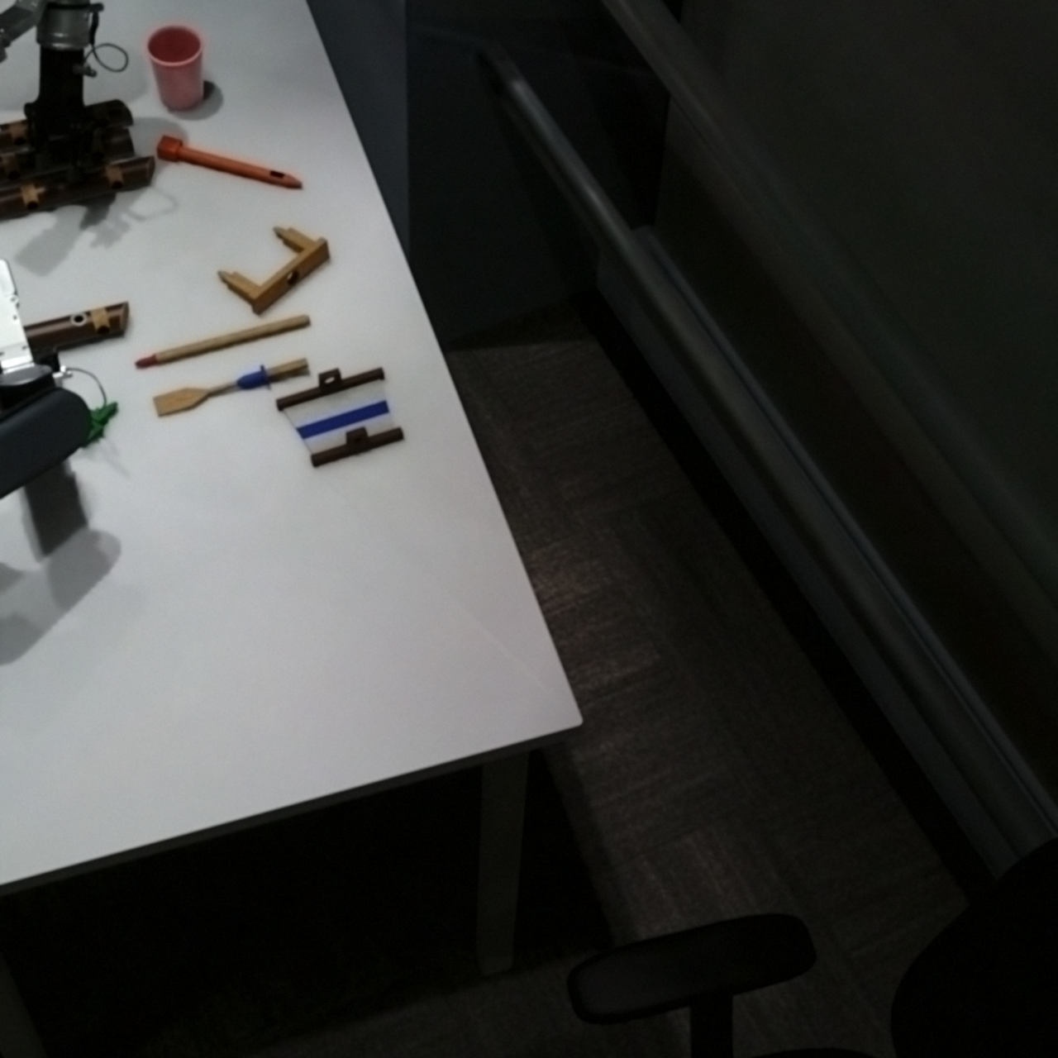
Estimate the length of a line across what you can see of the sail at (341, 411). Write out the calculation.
Actual size ≈ 10.6 cm
Edges: (294, 427), (385, 398)
Size in pixels = √((385 - 294)² + (427 - 398)²) = 96 px
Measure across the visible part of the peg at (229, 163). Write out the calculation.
Actual size ≈ 17.9 cm
Edges: (157, 145), (302, 182)
Size in pixels = √((302 - 157)² + (182 - 145)²) = 150 px
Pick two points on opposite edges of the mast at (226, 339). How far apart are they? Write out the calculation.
Actual size ≈ 20.0 cm
Edges: (134, 364), (309, 318)
Size in pixels = √((309 - 134)² + (364 - 318)²) = 181 px
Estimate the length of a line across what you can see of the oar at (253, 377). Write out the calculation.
Actual size ≈ 17.2 cm
Edges: (155, 407), (307, 362)
Size in pixels = √((307 - 155)² + (407 - 362)²) = 159 px
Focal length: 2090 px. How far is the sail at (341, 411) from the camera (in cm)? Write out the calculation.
Depth = focal length · actual size / size in pixels = 2090 · 10.6 / 96 = 230.8 cm
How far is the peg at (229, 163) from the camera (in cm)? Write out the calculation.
Depth = focal length · actual size / size in pixels = 2090 · 17.9 / 150 = 249.4 cm
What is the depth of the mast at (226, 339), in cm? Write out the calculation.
Depth = focal length · actual size / size in pixels = 2090 · 20.0 / 181 = 230.9 cm
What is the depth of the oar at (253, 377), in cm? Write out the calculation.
Depth = focal length · actual size / size in pixels = 2090 · 17.2 / 159 = 226.1 cm
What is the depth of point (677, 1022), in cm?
269.8
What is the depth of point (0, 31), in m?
2.193
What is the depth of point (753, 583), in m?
3.074
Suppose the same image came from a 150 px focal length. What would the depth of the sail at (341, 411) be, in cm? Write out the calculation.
Depth = focal length · actual size / size in pixels = 150 · 10.6 / 96 = 16.6 cm
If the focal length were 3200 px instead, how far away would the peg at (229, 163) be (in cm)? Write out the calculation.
Depth = focal length · actual size / size in pixels = 3200 · 17.9 / 150 = 381.9 cm
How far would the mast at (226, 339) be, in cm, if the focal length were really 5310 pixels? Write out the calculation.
Depth = focal length · actual size / size in pixels = 5310 · 20.0 / 181 = 586.7 cm
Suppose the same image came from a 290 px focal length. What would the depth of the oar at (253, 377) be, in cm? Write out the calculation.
Depth = focal length · actual size / size in pixels = 290 · 17.2 / 159 = 31.4 cm
